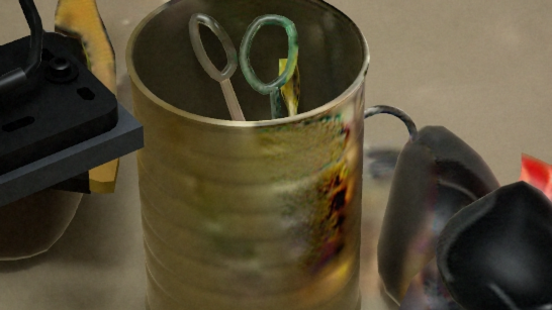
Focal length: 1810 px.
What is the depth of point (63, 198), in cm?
100.9
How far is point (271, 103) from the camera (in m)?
0.95
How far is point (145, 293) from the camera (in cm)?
100.4
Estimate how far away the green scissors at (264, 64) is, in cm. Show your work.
Actual size ≈ 2.9 cm
Endpoints: (238, 57), (293, 72)
Size in the image = sqrt((293 - 238)^2 + (72 - 57)^2) = 57 px
Depth = focal length * actual size / size in the image = 1810 * 2.9 / 57 = 92.1 cm
